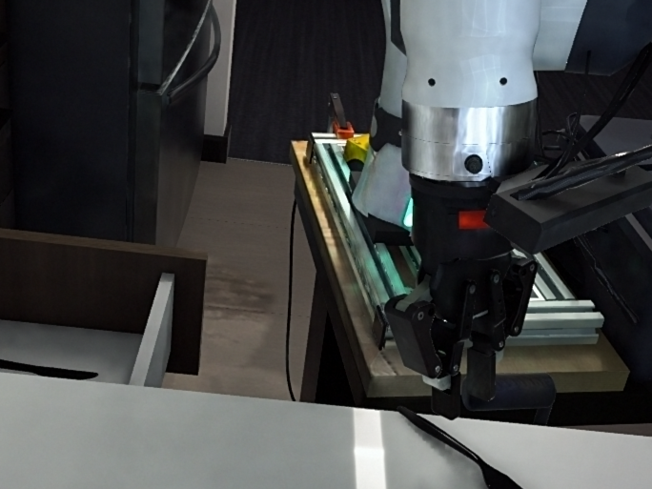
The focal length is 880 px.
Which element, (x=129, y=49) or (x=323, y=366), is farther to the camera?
(x=129, y=49)

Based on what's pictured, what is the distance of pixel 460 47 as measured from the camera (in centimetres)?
52.8

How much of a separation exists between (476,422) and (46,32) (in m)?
1.390

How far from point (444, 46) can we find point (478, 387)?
0.865 feet

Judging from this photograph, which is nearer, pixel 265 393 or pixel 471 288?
pixel 471 288

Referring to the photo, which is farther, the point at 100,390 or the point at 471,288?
the point at 100,390

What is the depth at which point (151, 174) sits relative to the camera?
1928mm

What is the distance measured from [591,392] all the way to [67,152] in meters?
1.292

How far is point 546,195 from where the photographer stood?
508 millimetres

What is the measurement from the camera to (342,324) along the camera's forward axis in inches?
42.68

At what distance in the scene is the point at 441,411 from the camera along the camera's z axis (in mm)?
637

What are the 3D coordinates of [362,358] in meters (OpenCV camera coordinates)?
(0.041, 0.127, 0.979)

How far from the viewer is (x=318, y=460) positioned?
2.105ft

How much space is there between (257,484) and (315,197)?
0.713 m

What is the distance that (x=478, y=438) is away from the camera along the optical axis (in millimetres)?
685

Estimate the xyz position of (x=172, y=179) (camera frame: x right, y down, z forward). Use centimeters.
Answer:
(-36.6, -15.4, 210.4)

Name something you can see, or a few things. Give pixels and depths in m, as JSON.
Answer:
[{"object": "black plastic knife", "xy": [20, 367], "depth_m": 0.907}]

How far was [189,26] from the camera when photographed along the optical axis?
204.9cm
